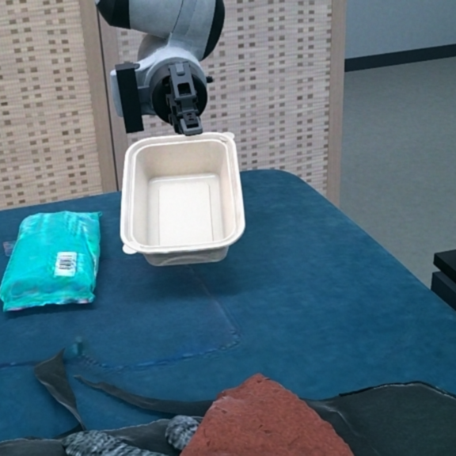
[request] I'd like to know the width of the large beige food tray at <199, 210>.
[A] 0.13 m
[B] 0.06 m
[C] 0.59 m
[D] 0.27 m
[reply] A
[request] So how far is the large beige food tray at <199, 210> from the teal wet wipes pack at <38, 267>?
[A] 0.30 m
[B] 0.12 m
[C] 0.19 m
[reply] C
